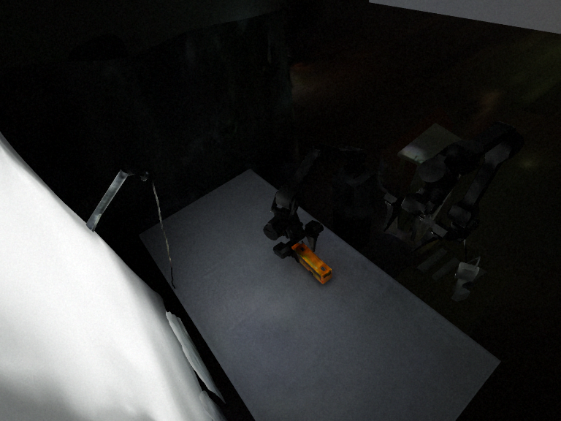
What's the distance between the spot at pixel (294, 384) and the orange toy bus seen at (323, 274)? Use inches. 13.2 inches.
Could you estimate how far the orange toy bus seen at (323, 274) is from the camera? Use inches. 41.3 inches.
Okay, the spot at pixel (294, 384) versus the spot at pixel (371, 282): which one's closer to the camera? The spot at pixel (294, 384).
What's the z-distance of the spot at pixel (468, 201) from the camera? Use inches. 39.7 inches.
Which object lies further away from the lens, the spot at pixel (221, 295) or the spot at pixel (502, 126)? The spot at pixel (221, 295).
